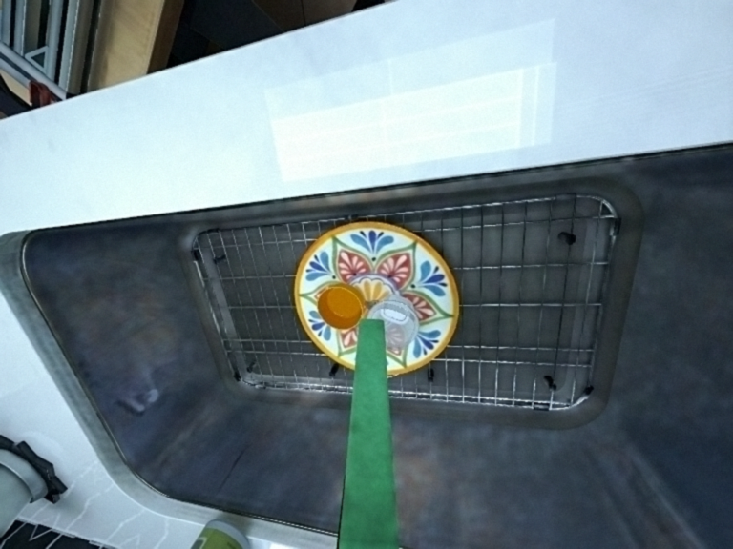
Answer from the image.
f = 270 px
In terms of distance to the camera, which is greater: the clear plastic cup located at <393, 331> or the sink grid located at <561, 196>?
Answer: The clear plastic cup.
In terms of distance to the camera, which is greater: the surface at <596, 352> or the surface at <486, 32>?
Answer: The surface at <596, 352>.
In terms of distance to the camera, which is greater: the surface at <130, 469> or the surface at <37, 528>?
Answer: The surface at <37, 528>.
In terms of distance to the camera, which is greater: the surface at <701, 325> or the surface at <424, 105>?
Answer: The surface at <701, 325>.
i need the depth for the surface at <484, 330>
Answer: 43.8 centimeters.
